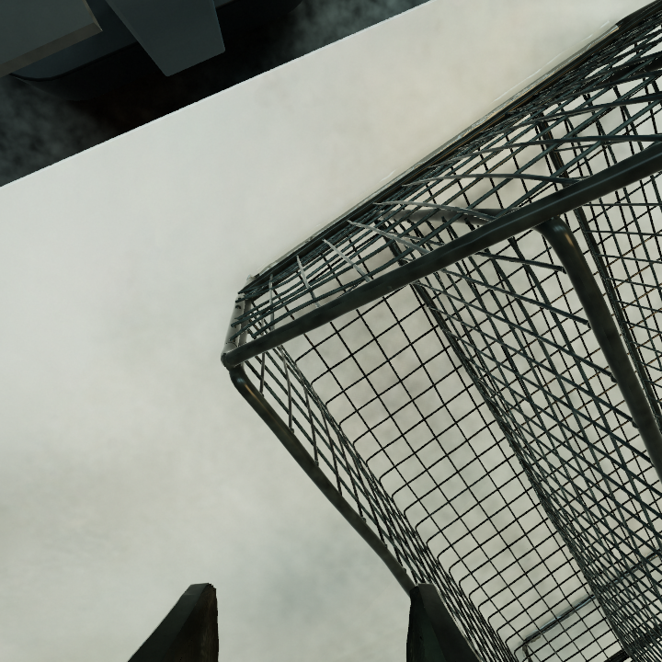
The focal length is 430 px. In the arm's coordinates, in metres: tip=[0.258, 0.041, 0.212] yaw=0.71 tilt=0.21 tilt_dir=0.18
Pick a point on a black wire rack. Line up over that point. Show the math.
Black wire rack: pixel (424, 170)
Going straight down, the gripper lands at: (283, 383)
Error right in the picture ~ 0.057 m
Error up in the picture ~ 0.108 m
Picture right, in the arm's axes = (cos(yaw), sin(yaw)) = (cos(0.71), sin(0.71)) = (0.758, 0.652)
Picture up, in the arm's axes = (-sin(yaw), cos(yaw)) = (-0.652, 0.758)
Move = error right * picture right + error up * picture up = 0.057 * (0.758, 0.652) + 0.108 * (-0.652, 0.758) = (-0.027, 0.119) m
Target = tip + move = (0.258, 0.041) + (-0.027, 0.119) = (0.231, 0.160) m
Length of the move = sqrt((-0.027)**2 + 0.119**2) = 0.122 m
Lined up before the move (within 0.02 m)? 0.122 >= 0.02, so no
